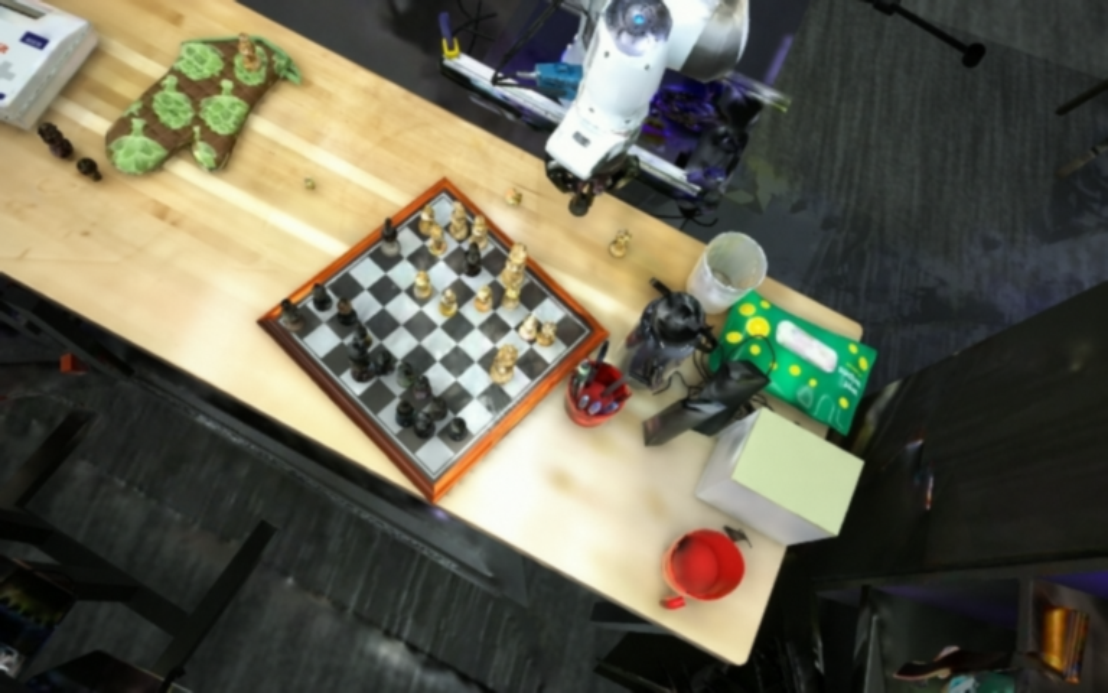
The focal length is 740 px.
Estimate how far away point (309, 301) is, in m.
1.11
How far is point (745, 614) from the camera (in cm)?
107.2
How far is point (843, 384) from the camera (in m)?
1.18
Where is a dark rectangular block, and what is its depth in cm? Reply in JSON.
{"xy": [670, 417], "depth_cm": 102.3}
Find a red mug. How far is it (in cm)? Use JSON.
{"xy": [690, 568], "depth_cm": 107.4}
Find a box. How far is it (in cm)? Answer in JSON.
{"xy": [766, 491], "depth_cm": 97.7}
